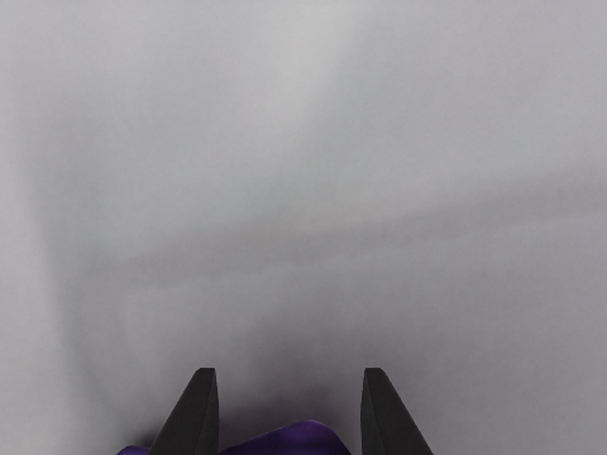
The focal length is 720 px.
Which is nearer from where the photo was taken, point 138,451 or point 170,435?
point 170,435

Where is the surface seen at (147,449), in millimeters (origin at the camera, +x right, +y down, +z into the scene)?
(-33, 46, 149)

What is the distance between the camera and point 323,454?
4.34 inches

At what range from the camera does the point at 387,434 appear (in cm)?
10.8

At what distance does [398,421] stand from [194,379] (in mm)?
36

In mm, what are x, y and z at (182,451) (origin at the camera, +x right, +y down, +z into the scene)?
(-17, 32, 103)

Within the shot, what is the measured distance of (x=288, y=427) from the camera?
0.10 metres

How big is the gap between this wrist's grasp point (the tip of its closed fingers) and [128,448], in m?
0.05

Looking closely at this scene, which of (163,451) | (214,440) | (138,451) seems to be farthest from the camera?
(138,451)

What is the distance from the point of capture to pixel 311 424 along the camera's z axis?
10.4 cm

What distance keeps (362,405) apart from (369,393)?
0.045 feet

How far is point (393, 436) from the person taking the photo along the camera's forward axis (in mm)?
108

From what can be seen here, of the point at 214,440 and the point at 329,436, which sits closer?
the point at 329,436

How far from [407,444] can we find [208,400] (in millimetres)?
33

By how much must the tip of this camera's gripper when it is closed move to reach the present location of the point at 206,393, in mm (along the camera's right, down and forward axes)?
(-14, -2, -14)

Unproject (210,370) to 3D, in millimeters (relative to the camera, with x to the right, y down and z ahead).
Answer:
(-16, 25, 126)

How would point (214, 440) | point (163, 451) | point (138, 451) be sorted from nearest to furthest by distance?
point (163, 451), point (214, 440), point (138, 451)

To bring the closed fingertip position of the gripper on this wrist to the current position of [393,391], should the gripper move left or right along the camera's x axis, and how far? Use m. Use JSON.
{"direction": "right", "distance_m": 0.018}

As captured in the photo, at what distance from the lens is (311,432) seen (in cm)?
10.3

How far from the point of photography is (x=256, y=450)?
0.11 meters

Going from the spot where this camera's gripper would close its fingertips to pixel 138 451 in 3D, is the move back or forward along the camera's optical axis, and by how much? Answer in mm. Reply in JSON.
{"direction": "forward", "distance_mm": 19}

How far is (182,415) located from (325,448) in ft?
0.08

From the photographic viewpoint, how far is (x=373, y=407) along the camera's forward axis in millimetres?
116

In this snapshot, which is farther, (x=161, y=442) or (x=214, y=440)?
(x=214, y=440)

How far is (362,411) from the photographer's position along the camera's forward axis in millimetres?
133
